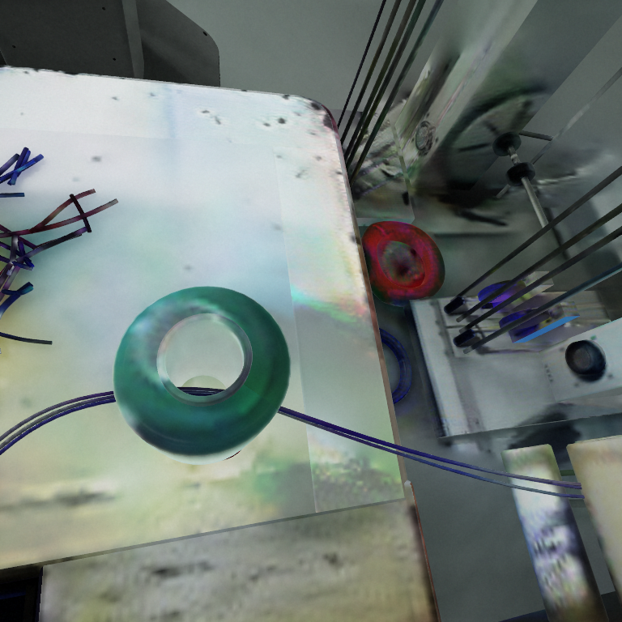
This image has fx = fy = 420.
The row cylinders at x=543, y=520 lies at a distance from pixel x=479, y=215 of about 146.9cm.
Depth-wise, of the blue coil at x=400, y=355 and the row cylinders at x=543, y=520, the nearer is the row cylinders.
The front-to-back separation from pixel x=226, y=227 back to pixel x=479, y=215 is 126.2cm.
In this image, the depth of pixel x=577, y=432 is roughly 122.8cm.
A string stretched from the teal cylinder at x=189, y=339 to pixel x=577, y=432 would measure 140.7cm.
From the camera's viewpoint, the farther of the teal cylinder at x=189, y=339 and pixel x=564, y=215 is pixel x=564, y=215.
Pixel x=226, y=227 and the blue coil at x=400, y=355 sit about 100.7cm from each other.
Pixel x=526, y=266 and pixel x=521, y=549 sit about 86.7cm from each other.
